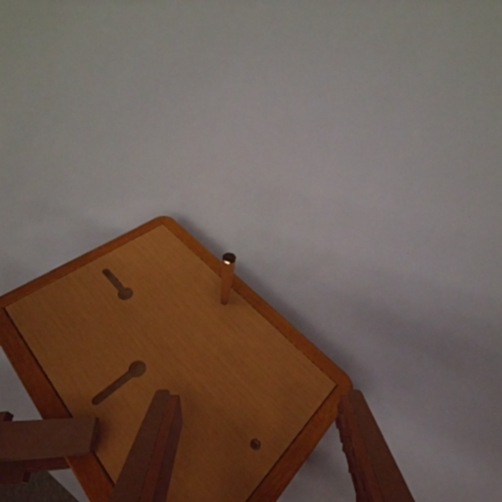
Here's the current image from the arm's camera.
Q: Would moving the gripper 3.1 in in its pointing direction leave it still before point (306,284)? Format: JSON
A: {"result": true}
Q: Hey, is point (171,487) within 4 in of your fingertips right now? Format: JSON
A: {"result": true}
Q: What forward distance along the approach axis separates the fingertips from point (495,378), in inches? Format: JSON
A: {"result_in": 2}
